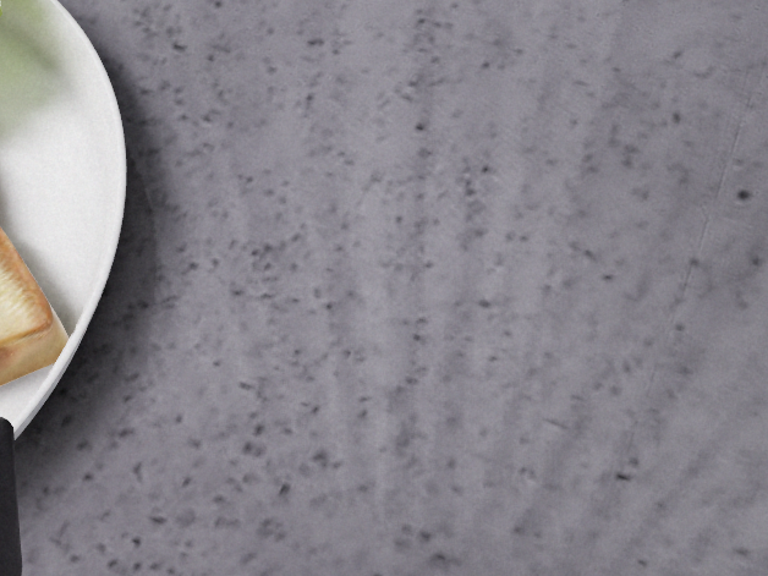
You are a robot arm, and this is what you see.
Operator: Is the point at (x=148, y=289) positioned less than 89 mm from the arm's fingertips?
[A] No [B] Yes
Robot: A
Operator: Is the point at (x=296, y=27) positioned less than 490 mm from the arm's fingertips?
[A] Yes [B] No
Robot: A
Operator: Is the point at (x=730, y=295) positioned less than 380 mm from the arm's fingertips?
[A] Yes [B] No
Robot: A
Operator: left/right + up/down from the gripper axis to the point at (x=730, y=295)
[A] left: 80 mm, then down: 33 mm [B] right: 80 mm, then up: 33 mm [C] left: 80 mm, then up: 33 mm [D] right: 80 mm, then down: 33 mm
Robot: D
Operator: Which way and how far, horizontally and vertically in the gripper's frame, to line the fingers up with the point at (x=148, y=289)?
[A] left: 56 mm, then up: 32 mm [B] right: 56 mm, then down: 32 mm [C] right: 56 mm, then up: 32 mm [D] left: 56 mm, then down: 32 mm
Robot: D
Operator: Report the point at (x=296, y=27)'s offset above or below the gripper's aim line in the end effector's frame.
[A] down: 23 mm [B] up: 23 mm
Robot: B
